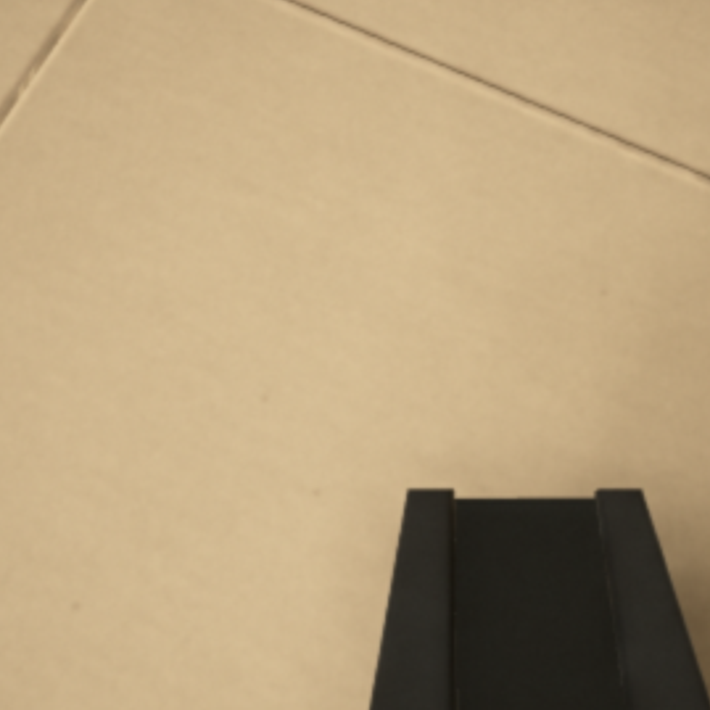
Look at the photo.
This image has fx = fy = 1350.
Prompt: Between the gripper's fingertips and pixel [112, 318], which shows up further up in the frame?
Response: Pixel [112, 318] is further up in the frame.

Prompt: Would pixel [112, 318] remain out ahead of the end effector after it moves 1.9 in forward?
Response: Yes

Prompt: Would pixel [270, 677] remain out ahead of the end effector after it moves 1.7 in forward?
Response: No

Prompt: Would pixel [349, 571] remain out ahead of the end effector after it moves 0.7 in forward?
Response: Yes

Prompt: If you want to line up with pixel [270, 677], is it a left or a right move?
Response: Left, no doubt.

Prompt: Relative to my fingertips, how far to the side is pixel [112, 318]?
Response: For pixel [112, 318]: 5.5 cm to the left.

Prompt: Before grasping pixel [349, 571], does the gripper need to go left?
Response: Yes

